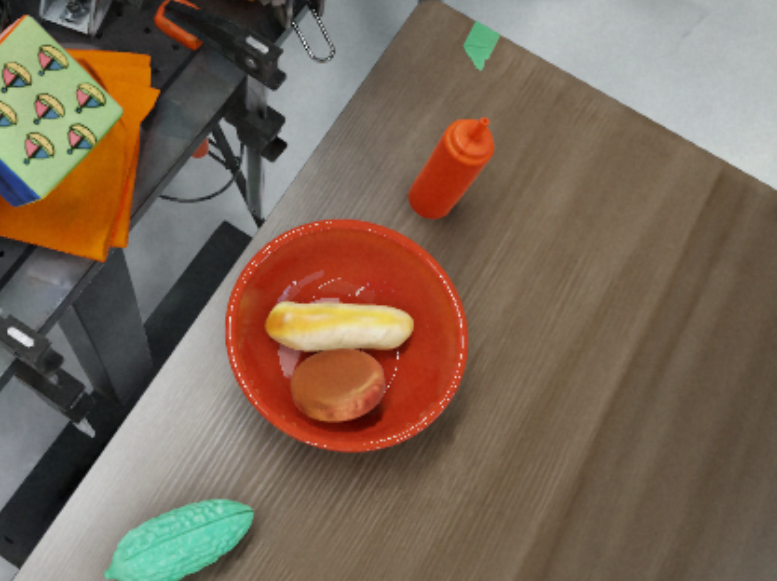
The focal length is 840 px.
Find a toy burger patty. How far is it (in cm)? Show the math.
Position in the image: (328, 388)
Endpoints: (290, 384), (385, 384)
Size in the image = 385 - 290 = 95 px
Actual size ≈ 6.3 cm
Distance = focal length × actual size / size in the image = 840 × 6.3 / 95 = 55.7 cm
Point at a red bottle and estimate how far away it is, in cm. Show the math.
Position in the image: (463, 142)
Endpoints: (432, 151), (473, 181)
Size in the image = √((473 - 432)² + (181 - 151)²) = 51 px
Actual size ≈ 3.5 cm
Distance = focal length × actual size / size in the image = 840 × 3.5 / 51 = 57.6 cm
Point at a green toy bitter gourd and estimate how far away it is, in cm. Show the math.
Position in the image: (144, 557)
Endpoints: (105, 577), (251, 509)
Size in the image = √((251 - 105)² + (577 - 509)²) = 161 px
Actual size ≈ 9.8 cm
Distance = focal length × actual size / size in the image = 840 × 9.8 / 161 = 51.1 cm
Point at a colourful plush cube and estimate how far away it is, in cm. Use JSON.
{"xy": [4, 94], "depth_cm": 47.9}
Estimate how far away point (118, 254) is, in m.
0.84
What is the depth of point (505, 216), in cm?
64.5
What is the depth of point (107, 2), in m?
0.62
